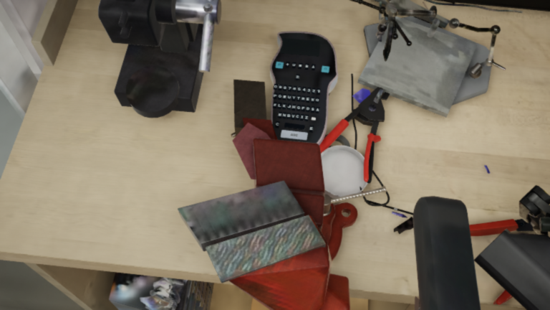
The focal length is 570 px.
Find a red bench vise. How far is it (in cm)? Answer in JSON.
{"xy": [270, 259], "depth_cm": 61.9}
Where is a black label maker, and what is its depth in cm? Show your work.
Position in the image: (298, 118)
Edge pixels: (272, 83), (331, 90)
Apparent size = √((331 − 272)² + (90 − 83)²) = 59 px
Actual size ≈ 9.3 cm
Distance from the camera = focal length × actual size ÷ apparent size = 570 × 9.3 ÷ 59 = 89.8 cm
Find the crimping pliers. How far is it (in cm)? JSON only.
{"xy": [375, 113], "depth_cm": 87.5}
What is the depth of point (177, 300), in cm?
115.8
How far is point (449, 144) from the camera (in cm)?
87.0
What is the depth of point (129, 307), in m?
1.192
